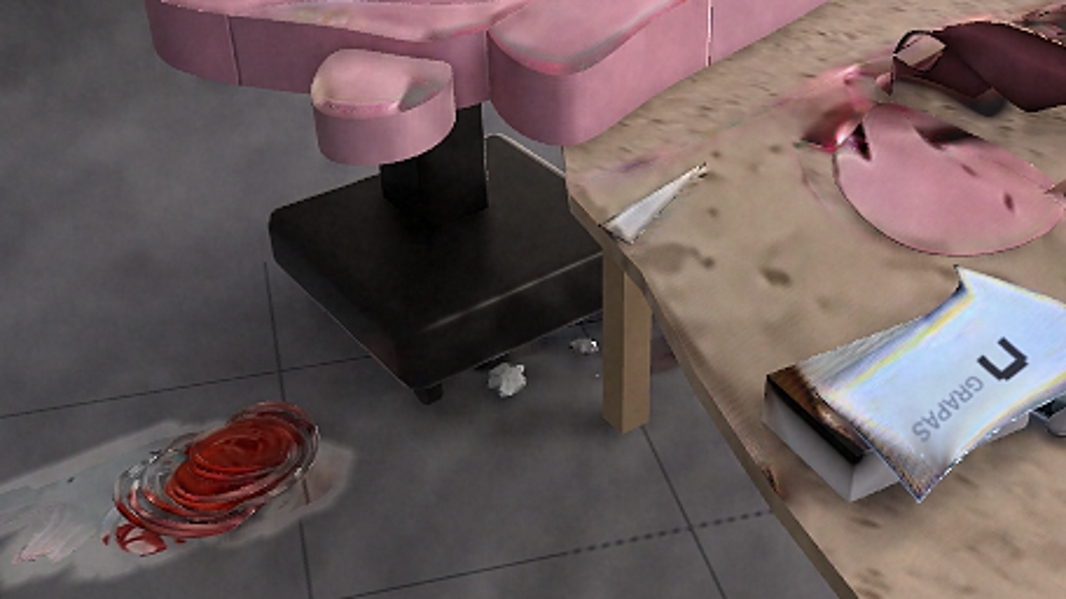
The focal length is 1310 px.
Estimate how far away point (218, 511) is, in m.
2.160
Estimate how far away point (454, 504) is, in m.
2.208
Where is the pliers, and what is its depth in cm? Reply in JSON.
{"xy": [1062, 427], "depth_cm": 85.9}
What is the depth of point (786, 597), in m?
2.035
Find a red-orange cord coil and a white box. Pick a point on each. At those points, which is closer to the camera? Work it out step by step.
Red-orange cord coil: at (244, 445), depth: about 219.9 cm
White box: at (1046, 352), depth: about 87.0 cm
Compare the depths: 87.0 < 219.9
Answer: white box
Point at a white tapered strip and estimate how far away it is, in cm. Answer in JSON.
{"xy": [637, 221], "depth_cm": 108.4}
